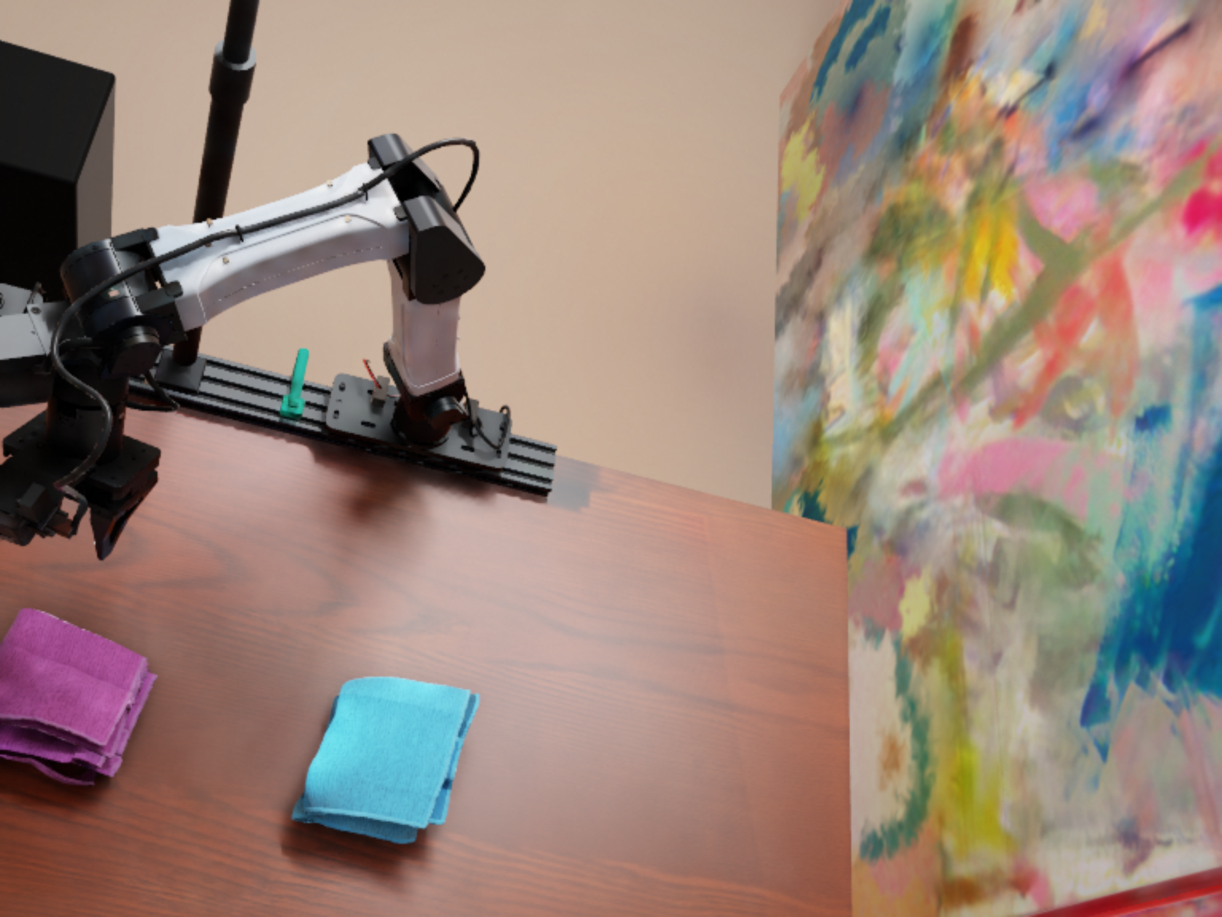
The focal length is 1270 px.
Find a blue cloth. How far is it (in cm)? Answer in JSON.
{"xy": [387, 737], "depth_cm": 119.1}
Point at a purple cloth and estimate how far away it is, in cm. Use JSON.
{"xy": [50, 693], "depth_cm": 110.0}
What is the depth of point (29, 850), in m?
1.10
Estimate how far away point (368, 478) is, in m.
1.38
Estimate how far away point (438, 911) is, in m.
1.20
